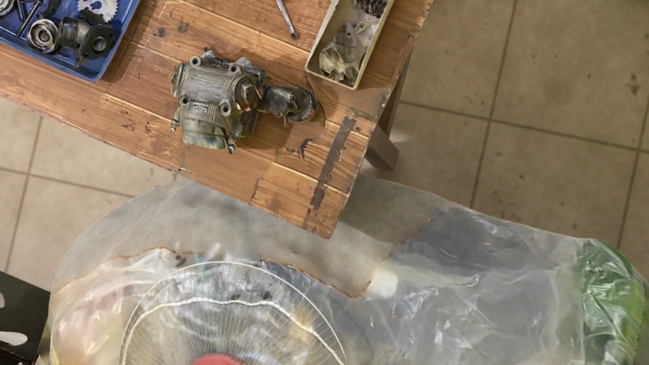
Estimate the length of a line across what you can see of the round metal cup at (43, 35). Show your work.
Actual span ~ 5.6 cm
Edges: (37, 50), (51, 20)
Span in pixels = sqrt((51 - 37)**2 + (50 - 20)**2) = 33 px
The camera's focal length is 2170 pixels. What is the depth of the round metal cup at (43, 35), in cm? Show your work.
Depth = focal length * actual span / span in pixels = 2170 * 5.6 / 33 = 368.2 cm
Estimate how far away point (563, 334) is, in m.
3.69
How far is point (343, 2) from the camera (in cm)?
363.7
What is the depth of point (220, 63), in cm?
359.0
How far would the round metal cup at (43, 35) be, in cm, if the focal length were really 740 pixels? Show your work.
Depth = focal length * actual span / span in pixels = 740 * 5.6 / 33 = 125.6 cm
